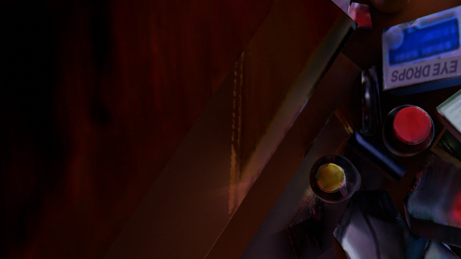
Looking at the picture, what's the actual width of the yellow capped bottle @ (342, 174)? 34 mm.
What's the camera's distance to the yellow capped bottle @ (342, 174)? 332 mm.
